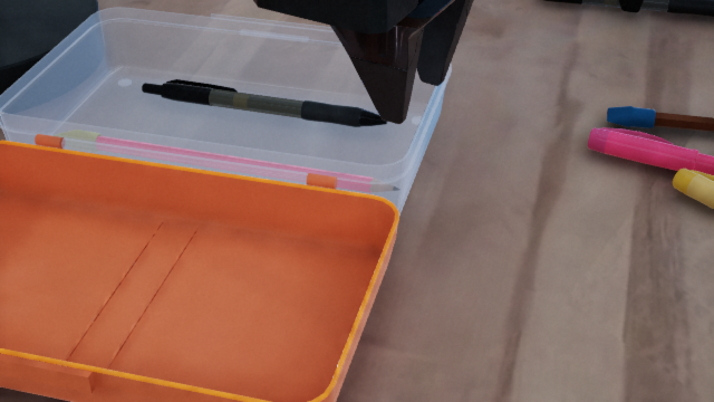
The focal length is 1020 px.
Depth of the yellow highlighter at (x=695, y=190) from the viewer?
A. 5.9 cm
B. 12.0 cm
C. 24.3 cm
D. 49.1 cm
Answer: D
How far does the camera sit from the pen at (x=184, y=91)?
A. 56.9 cm
B. 19.0 cm
C. 11.0 cm
D. 32.9 cm
Answer: A
I need to know: is the brown pencil at (x=636, y=118) over 100 cm from the camera?
A. Yes
B. No
Answer: B
The spot at (x=493, y=284) — depth?
A. 25.9 cm
B. 77.8 cm
C. 44.9 cm
D. 15.0 cm
Answer: C
Please tell me the depth of the spot at (x=667, y=57) as seen from the camera.
A. 36.5 cm
B. 62.1 cm
Answer: B
Which one is farther, camera-wise: the pink highlighter at (x=619, y=137) or the spot at (x=118, y=377)?
A. the pink highlighter at (x=619, y=137)
B. the spot at (x=118, y=377)
Answer: A
distance from camera to the spot at (x=48, y=269)?
A. 45.5 cm
B. 66.5 cm
Answer: A
How far is the spot at (x=280, y=247) from me, looking through this camera?
A. 83.4 cm
B. 149.3 cm
C. 46.6 cm
Answer: C
